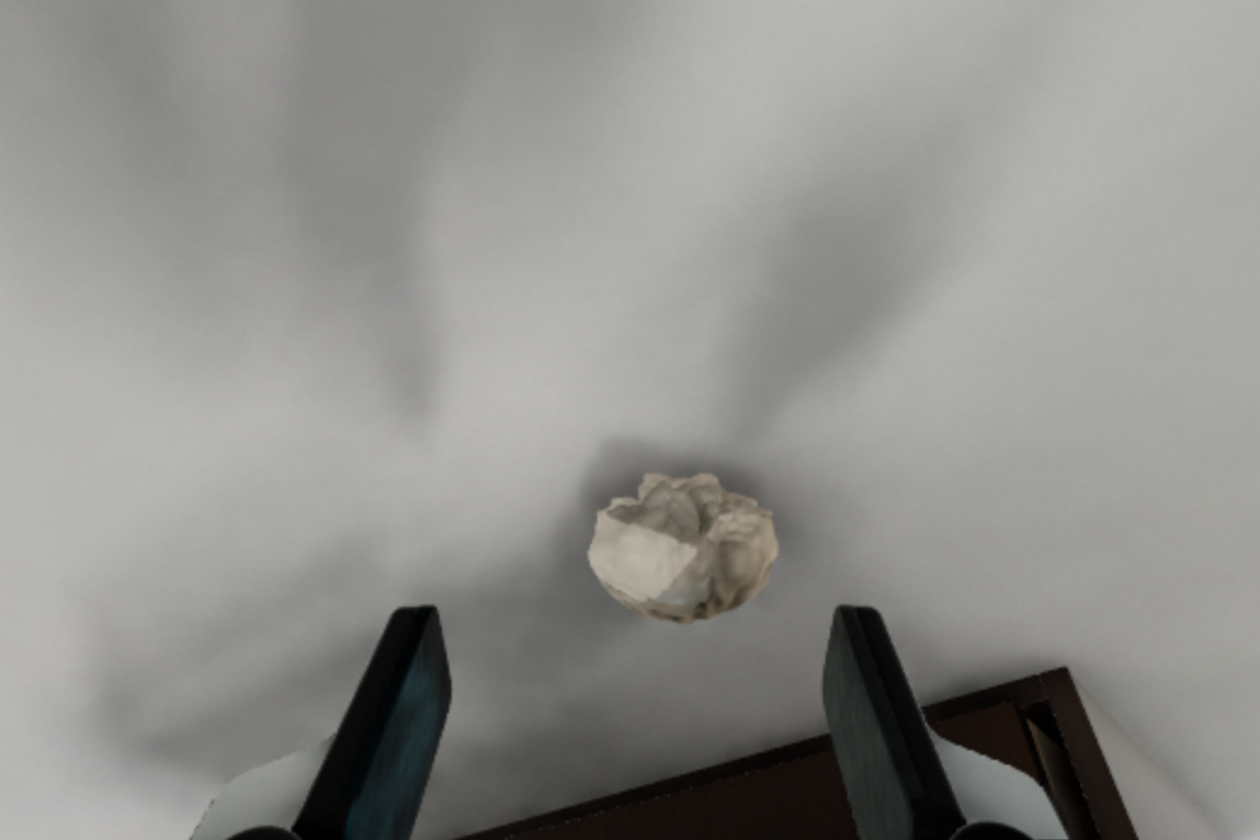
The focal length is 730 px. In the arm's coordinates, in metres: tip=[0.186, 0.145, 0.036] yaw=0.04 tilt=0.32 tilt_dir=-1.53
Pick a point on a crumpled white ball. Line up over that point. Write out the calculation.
Crumpled white ball: at (697, 532)
Spot straight below the gripper: (642, 439)
Gap right in the picture ≈ 0.012 m
Gap up in the picture ≈ -0.008 m
Picture right, in the arm's axes = (cos(yaw), sin(yaw)) = (cos(0.04), sin(0.04)) = (0.999, 0.040)
Picture up, in the arm's axes = (-sin(yaw), cos(yaw)) = (-0.040, 0.999)
Move = gap right * picture right + gap up * picture up = 0.012 * (0.999, 0.040) + (-0.008) * (-0.040, 0.999) = (0.012, -0.008) m
Goal = tip + move = (0.186, 0.145) + (0.012, -0.008) = (0.198, 0.137) m
Distance to move = sqrt(0.012^2 + (-0.008)^2) = 0.014 m
Already lined up (within 0.02 m)? 0.014 < 0.02, so yes
